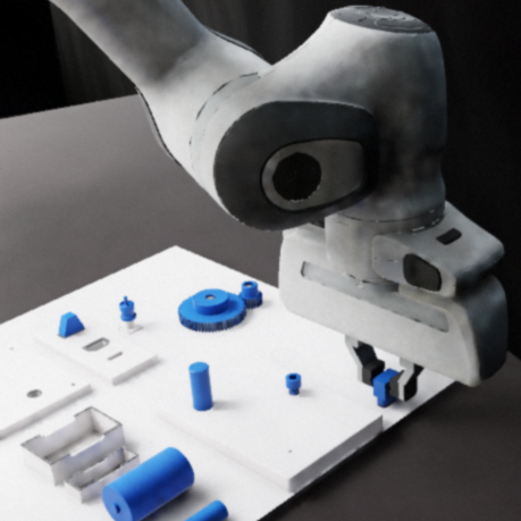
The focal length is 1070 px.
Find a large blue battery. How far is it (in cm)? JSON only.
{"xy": [141, 481], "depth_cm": 74.2}
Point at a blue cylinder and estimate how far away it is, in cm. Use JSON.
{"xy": [195, 368], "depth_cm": 83.1}
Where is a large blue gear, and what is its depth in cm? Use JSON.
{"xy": [226, 308], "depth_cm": 98.7}
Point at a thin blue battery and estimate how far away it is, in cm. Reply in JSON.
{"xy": [218, 509], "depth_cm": 74.4}
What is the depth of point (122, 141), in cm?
141.6
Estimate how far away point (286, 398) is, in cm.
85.6
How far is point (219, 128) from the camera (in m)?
0.672
